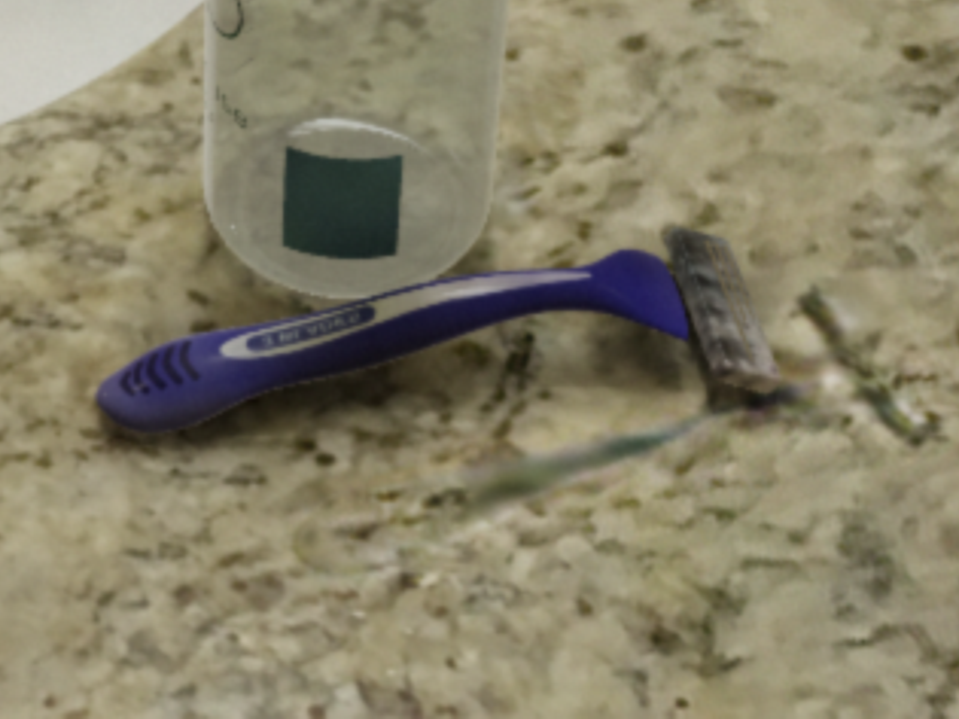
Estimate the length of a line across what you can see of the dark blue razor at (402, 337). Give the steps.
Physical span ≈ 11.3 cm
Edge pixels: (98, 392), (675, 289)
Span in pixels = √((675 − 98)² + (392 − 289)²) = 586 px
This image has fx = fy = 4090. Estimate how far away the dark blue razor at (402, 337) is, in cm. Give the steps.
Depth = focal length × physical span ÷ span in pixels = 4090 × 11.3 ÷ 586 = 78.9 cm
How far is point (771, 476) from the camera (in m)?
0.77
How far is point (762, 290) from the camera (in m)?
0.81
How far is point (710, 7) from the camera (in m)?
0.86
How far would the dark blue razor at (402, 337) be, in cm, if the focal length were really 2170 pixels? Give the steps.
Depth = focal length × physical span ÷ span in pixels = 2170 × 11.3 ÷ 586 = 41.8 cm
